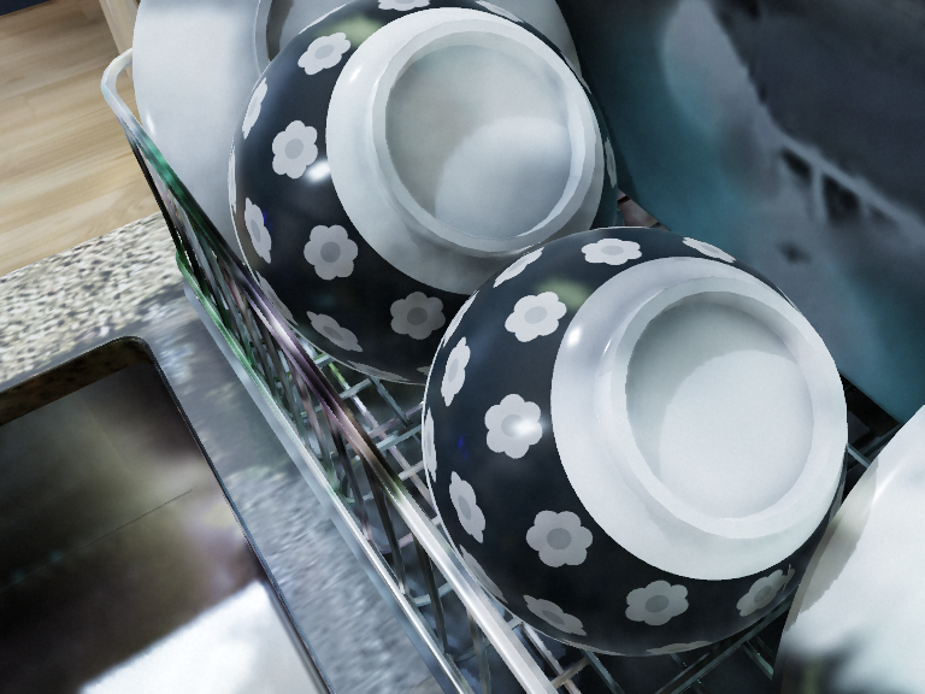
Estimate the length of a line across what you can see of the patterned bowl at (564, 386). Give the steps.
Actual size: about 12.3 cm
Edges: (634, 226), (634, 656)
Apparent size = 656 - 226 = 430 px
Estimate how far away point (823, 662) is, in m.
0.21
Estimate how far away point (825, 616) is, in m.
0.22
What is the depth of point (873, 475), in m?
0.23
